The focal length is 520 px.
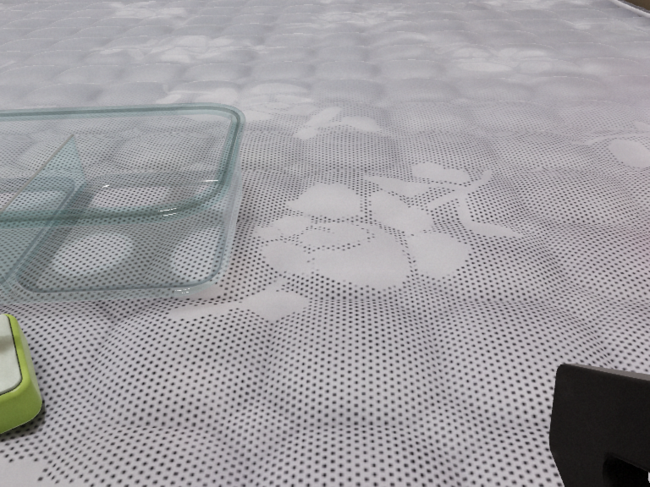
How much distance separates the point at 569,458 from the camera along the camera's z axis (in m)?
0.073

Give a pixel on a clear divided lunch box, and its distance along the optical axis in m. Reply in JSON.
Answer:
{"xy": [146, 253], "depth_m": 0.227}

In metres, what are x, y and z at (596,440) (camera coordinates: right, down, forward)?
(0.035, 0.025, 0.066)

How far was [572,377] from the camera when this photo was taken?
0.236ft

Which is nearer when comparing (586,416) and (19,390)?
(586,416)

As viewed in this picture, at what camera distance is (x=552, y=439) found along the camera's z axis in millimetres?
78

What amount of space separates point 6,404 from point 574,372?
0.187m

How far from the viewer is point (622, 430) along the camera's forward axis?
60 millimetres

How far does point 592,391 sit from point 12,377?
0.192 m

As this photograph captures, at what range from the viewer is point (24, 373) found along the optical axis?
0.621 ft

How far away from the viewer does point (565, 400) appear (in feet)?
0.243

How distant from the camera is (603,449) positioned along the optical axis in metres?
0.064

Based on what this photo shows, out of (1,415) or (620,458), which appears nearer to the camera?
(620,458)

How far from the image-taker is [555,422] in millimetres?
77

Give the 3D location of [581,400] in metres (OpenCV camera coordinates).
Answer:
(0.035, 0.021, 0.070)

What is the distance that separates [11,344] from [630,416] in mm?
211
